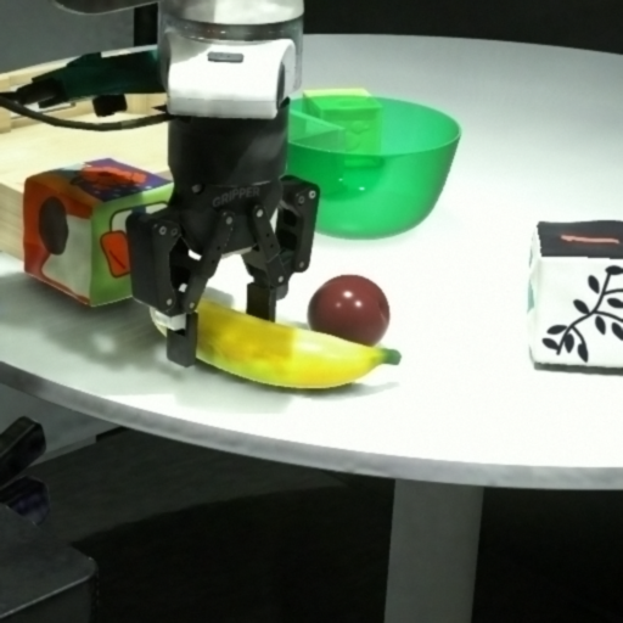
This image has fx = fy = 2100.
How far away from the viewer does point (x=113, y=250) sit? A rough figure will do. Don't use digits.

one hundred forty-two centimetres

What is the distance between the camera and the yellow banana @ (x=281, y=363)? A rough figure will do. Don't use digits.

one hundred thirty centimetres

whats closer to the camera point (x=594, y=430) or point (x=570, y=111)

point (x=594, y=430)

